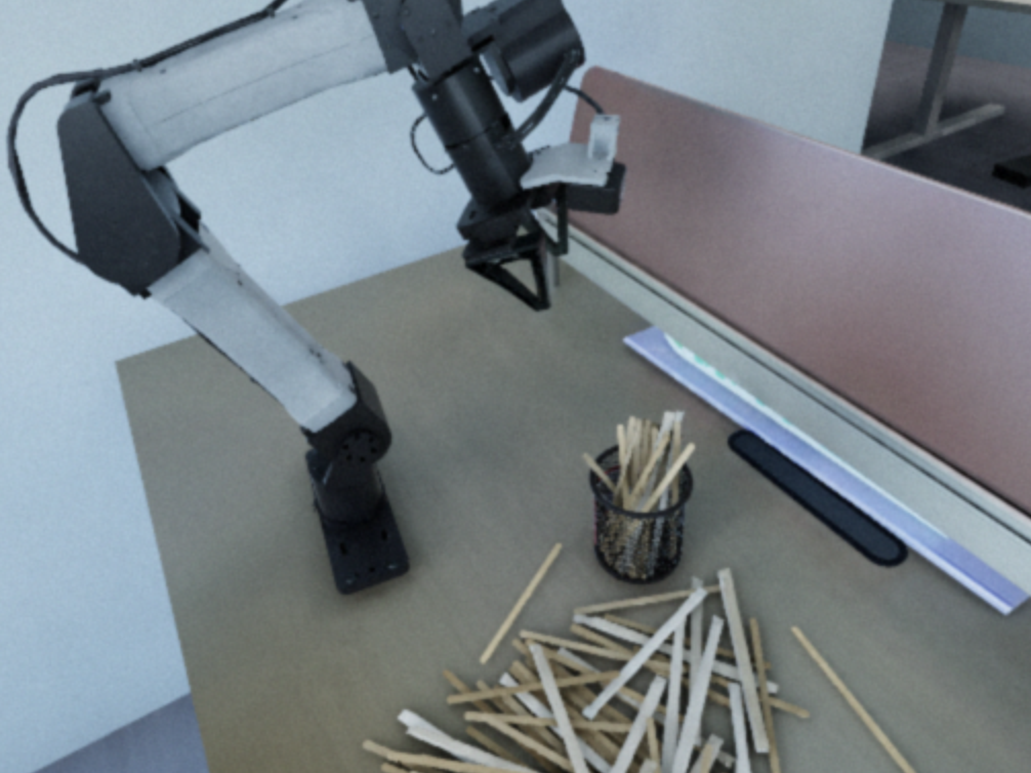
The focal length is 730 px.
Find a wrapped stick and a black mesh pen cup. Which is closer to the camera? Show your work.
Wrapped stick: at (669, 749), depth ≈ 54.2 cm
Black mesh pen cup: at (661, 573), depth ≈ 67.4 cm
Compare the depths: 54.2 < 67.4
Closer: wrapped stick
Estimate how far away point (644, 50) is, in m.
1.24
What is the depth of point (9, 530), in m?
1.07
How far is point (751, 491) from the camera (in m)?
0.75
